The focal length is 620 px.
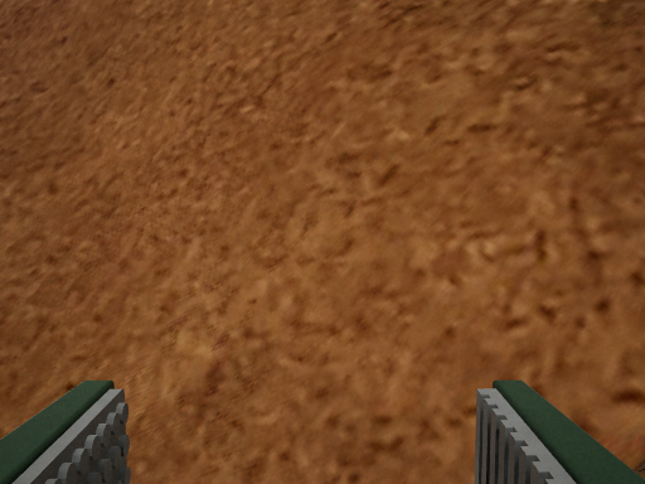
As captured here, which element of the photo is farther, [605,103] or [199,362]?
[199,362]

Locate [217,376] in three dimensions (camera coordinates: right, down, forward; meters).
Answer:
(-0.031, 0.039, 0.180)

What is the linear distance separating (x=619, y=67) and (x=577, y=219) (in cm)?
4.8

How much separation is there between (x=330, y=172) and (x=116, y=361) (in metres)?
0.090

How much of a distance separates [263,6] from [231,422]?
16.4 cm

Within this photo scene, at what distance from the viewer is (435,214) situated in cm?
16.8

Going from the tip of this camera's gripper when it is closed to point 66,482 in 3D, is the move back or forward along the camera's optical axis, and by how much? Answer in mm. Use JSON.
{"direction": "back", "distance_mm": 27}

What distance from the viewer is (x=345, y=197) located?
0.610 ft

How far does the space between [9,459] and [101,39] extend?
0.272 metres

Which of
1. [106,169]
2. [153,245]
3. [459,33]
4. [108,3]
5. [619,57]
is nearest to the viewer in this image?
[619,57]

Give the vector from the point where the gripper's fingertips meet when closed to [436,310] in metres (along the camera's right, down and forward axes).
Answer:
(0.032, -0.016, 0.058)

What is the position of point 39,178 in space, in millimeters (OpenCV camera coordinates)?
(-121, -27, 264)

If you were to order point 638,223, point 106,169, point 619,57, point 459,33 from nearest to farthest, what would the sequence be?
point 638,223, point 619,57, point 459,33, point 106,169

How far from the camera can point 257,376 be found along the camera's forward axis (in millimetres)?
174

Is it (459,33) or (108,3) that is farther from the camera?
(108,3)

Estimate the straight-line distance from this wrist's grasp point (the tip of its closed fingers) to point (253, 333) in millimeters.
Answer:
84

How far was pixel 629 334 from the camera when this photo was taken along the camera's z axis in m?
0.133

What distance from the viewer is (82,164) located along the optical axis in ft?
0.849

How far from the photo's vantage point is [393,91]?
0.194 meters

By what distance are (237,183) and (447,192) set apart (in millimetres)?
77

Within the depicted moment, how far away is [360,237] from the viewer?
0.582 feet

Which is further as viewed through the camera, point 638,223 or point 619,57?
point 619,57

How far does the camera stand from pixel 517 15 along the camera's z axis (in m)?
0.190

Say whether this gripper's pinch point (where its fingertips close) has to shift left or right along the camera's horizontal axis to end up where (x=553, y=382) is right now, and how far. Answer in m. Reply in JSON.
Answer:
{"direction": "right", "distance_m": 0.054}

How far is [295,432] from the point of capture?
0.529ft

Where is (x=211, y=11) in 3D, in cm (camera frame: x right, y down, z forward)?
(-4.8, -9.8, 26.4)

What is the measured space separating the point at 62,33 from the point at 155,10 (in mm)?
69
